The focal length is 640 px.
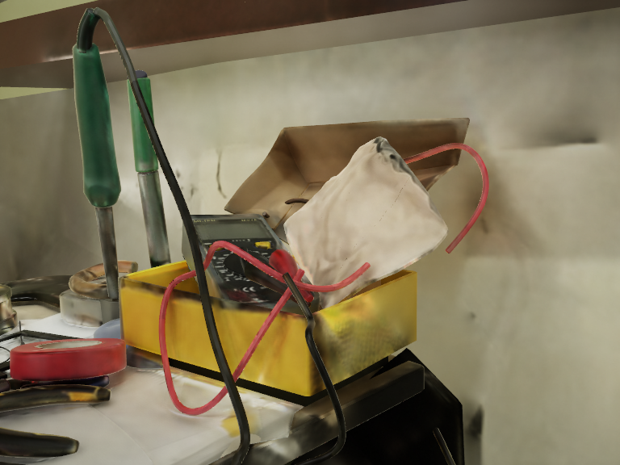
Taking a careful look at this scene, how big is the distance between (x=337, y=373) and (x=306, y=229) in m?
0.139

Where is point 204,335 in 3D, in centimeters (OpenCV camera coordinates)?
(-6.8, 6.6, 41.2)

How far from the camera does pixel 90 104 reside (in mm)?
469

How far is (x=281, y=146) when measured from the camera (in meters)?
0.594

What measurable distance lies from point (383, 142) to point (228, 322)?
0.547ft

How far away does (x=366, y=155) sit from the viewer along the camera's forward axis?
0.466m

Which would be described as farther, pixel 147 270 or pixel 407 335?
pixel 147 270

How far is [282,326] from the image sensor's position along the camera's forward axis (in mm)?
371

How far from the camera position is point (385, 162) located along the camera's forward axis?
43.6 centimetres

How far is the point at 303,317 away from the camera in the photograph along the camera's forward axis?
0.361 metres

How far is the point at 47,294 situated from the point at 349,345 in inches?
15.50

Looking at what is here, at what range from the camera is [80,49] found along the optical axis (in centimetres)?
45.3

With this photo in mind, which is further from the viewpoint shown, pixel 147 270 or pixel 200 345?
pixel 147 270

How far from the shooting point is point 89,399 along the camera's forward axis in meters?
0.400

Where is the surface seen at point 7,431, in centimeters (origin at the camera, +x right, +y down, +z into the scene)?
(-16.0, 10.5, 33.9)

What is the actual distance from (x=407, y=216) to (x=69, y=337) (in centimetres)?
30.0

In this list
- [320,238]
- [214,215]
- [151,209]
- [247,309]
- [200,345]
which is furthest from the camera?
[151,209]
